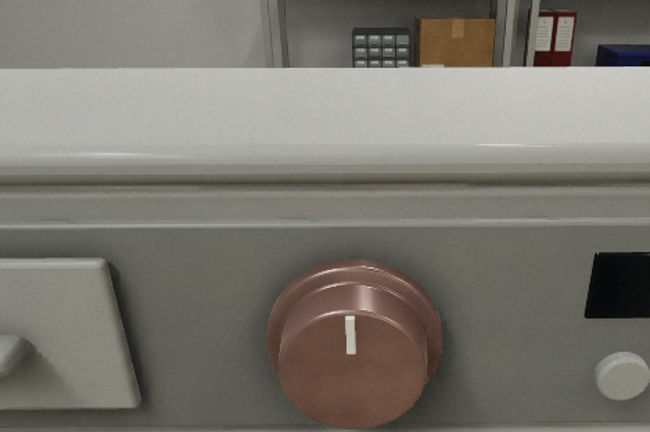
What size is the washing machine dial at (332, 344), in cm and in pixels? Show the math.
True size ≈ 4.9 cm
Edges: (266, 344), (441, 344)
Apparent size = 441 - 266 = 175 px
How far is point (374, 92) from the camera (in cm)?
21.0
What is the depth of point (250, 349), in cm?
16.7
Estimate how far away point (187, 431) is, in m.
0.18
